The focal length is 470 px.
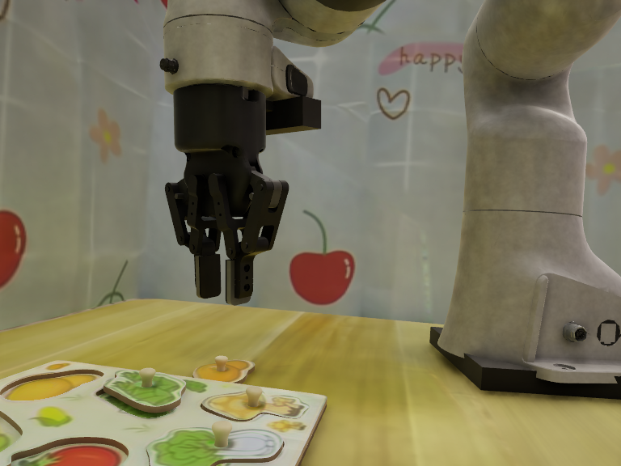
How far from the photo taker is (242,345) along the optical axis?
49.6cm

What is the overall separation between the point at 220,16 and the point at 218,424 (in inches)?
10.87

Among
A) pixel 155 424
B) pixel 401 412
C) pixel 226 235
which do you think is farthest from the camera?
pixel 226 235

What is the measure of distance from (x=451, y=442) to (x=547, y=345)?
170 mm

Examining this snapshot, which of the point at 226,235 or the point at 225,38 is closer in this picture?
the point at 225,38

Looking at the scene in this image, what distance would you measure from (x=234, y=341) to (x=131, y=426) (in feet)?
0.804

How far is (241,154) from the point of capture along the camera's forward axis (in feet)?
1.186

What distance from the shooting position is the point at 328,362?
452mm

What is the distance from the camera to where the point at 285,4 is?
1.231ft

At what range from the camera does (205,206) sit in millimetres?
391

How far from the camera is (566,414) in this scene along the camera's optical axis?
350 millimetres

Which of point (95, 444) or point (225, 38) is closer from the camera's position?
point (95, 444)

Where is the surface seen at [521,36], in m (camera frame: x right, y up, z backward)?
(0.184, 0.170, -0.405)

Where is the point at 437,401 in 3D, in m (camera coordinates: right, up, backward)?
(0.098, -0.130, -0.360)

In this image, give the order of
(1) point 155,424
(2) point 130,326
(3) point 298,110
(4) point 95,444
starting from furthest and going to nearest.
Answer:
(2) point 130,326
(3) point 298,110
(1) point 155,424
(4) point 95,444

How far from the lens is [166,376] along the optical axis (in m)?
0.340

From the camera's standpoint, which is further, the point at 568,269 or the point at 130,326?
the point at 130,326

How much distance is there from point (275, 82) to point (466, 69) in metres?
0.254

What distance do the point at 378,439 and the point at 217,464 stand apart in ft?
0.345

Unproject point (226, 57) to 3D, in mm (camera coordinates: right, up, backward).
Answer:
(-62, 130, -344)

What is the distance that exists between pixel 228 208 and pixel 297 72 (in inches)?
5.44

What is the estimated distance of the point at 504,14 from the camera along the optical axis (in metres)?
0.407

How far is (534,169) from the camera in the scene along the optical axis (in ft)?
1.379
